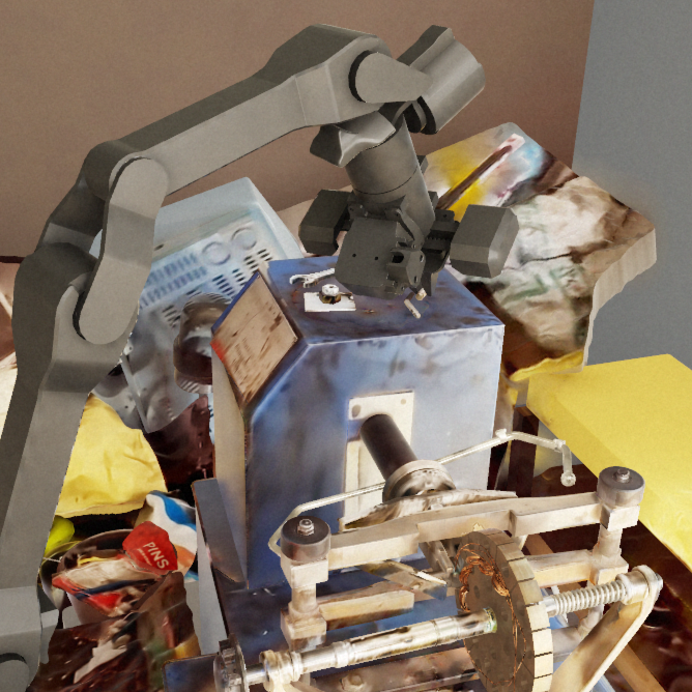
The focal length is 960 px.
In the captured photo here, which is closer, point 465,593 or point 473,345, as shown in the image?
point 465,593

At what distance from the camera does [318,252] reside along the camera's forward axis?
0.84 meters

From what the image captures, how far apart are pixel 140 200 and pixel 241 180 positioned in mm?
1366

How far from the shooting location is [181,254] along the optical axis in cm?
168.1

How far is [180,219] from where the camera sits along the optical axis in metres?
1.79

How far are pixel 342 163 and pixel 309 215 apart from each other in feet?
0.46

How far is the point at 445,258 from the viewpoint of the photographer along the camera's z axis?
0.81 metres

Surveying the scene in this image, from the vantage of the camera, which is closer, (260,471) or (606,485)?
(606,485)

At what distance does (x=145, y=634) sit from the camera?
44.06 inches

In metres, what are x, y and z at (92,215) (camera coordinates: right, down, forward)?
(-0.171, -0.088, 0.644)

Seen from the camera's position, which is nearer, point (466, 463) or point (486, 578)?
point (486, 578)

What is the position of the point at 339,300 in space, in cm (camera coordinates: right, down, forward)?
(-0.6, -4.3, 90.2)

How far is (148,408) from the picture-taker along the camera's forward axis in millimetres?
1845

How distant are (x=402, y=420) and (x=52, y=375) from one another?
1.223 ft

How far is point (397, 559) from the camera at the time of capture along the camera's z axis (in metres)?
0.97

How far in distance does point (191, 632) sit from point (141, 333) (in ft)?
2.54

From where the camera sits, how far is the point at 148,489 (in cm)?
178.7
